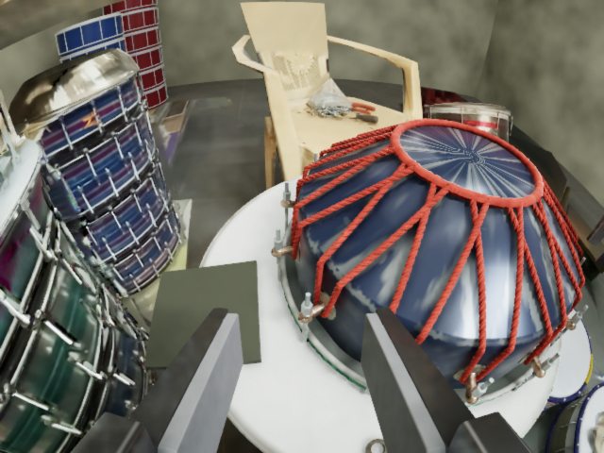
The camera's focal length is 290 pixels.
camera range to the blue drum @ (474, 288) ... 19.4 centimeters.
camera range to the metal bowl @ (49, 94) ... 40.0 centimeters.
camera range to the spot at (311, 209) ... 29.1 centimeters.
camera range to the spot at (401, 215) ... 23.5 centimeters.
